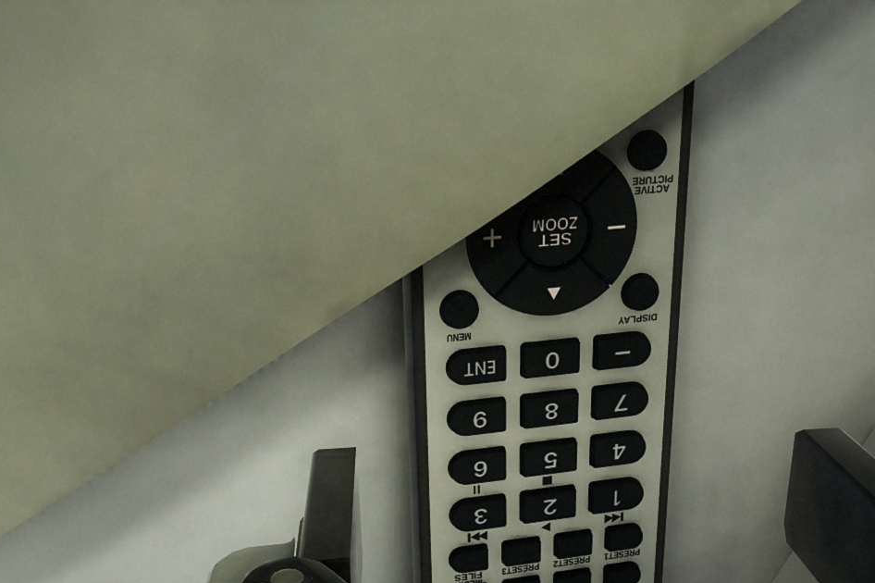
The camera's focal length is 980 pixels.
Closer to the TCP: the spot at pixel [768, 523] or the spot at pixel [379, 496]? The spot at pixel [379, 496].
